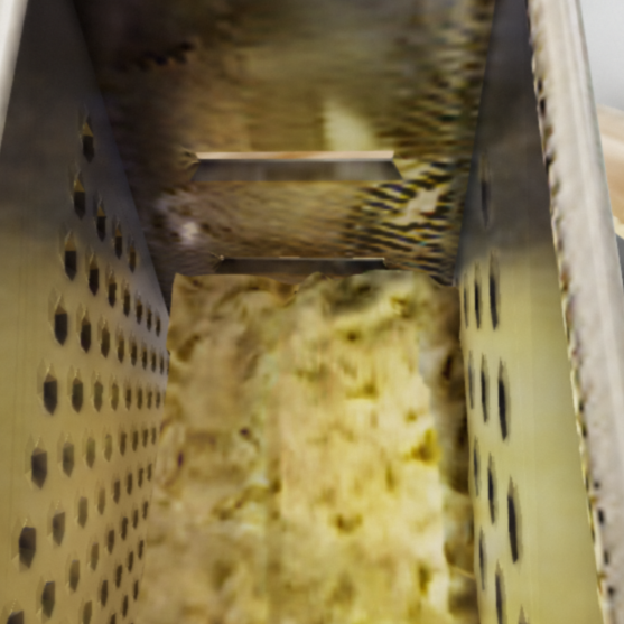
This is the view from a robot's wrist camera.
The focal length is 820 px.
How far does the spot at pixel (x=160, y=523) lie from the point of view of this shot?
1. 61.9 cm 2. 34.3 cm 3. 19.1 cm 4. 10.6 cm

4

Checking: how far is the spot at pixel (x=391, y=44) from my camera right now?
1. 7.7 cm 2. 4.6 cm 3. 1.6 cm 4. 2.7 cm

1

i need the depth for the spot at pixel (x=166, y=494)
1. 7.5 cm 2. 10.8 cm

2

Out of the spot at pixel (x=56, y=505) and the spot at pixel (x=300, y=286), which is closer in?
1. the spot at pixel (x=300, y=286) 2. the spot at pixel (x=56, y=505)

2

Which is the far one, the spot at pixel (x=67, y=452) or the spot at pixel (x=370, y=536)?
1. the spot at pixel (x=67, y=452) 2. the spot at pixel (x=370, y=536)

2

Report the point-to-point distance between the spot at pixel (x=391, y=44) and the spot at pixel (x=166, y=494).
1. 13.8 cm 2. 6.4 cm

2

